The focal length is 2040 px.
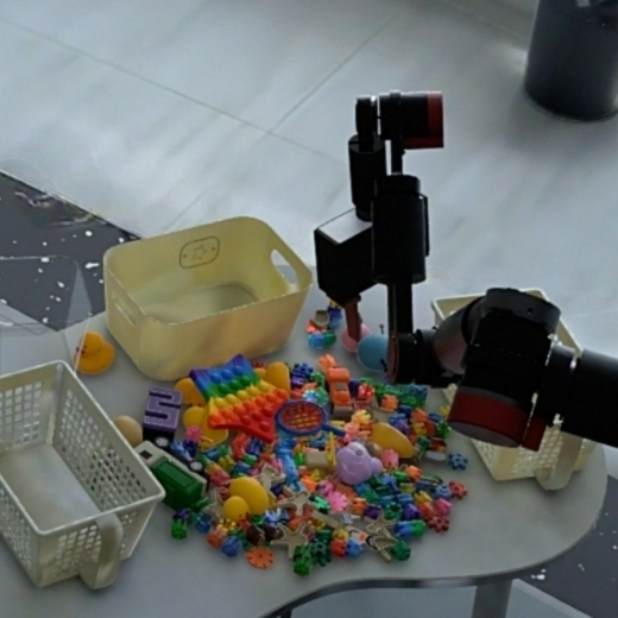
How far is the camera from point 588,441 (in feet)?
7.917

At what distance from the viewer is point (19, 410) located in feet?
7.527

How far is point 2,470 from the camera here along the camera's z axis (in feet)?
7.525

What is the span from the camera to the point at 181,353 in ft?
7.970

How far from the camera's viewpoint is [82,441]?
2.281 m

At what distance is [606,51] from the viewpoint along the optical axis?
3.895 meters

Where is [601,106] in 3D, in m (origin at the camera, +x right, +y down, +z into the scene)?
(0.573, -0.397, 3.995)

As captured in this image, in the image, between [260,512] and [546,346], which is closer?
[546,346]

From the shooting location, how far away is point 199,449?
236.8cm

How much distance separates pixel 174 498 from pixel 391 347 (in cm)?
29.7

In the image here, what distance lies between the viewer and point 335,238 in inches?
93.03

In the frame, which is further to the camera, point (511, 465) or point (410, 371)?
point (511, 465)

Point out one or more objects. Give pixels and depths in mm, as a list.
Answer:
- cream mesh basket (46, 485): 2286 mm
- yellow storage box (190, 287): 2594 mm
- black waste bin (571, 30): 3878 mm

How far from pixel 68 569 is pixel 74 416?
0.195 meters

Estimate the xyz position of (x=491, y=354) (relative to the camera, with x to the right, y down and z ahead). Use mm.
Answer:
(170, 43, 1899)

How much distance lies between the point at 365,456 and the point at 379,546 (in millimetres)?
112

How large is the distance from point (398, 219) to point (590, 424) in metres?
0.444

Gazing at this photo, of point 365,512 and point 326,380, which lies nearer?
point 365,512
